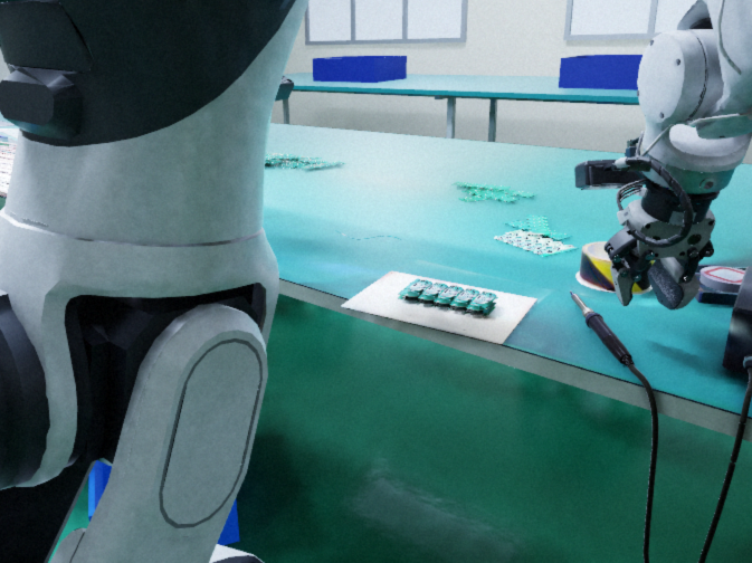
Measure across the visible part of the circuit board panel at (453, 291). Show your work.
Physical span ~ 10.6 cm
Edge pixels: (411, 283), (493, 299)
Apparent span = sqrt((493 - 411)**2 + (299 - 283)**2) = 84 px
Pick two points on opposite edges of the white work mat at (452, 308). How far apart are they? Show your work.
Physical span ~ 20.3 cm
Edge pixels: (361, 291), (519, 322)
Apparent span = sqrt((519 - 361)**2 + (322 - 291)**2) = 161 px
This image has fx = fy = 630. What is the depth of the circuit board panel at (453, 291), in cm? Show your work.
Depth = focal length * physical span / apparent span = 630 * 10.6 / 84 = 79.5 cm
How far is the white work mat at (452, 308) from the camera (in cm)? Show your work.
Depth = focal length * physical span / apparent span = 630 * 20.3 / 161 = 79.4 cm
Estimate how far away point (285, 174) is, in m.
1.549
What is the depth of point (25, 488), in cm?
63.2
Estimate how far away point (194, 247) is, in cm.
48.2
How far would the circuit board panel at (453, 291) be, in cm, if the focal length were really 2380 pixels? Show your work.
Depth = focal length * physical span / apparent span = 2380 * 10.6 / 84 = 300.3 cm
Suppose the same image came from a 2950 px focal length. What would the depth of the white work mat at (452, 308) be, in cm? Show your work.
Depth = focal length * physical span / apparent span = 2950 * 20.3 / 161 = 372.0 cm
